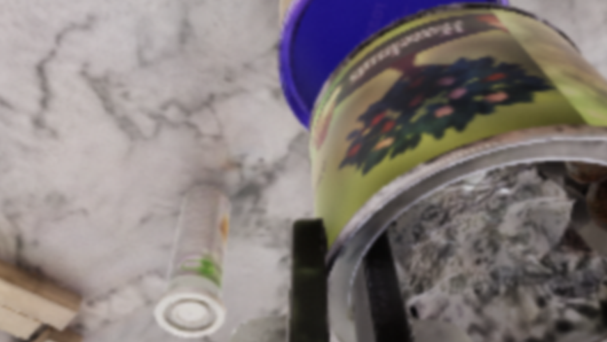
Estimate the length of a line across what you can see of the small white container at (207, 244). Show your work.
Actual size ≈ 2.7 cm
Opposite edges: (176, 236), (226, 243)
Apparent size = sqrt((226 - 176)^2 + (243 - 236)^2) = 50 px
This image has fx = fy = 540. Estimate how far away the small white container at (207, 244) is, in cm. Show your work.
Distance = focal length * actual size / apparent size = 540 * 2.7 / 50 = 29.2 cm
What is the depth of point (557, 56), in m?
0.120
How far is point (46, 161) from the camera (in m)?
0.313
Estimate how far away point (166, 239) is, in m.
0.351
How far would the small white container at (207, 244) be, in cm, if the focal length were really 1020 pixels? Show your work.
Distance = focal length * actual size / apparent size = 1020 * 2.7 / 50 = 55.1 cm
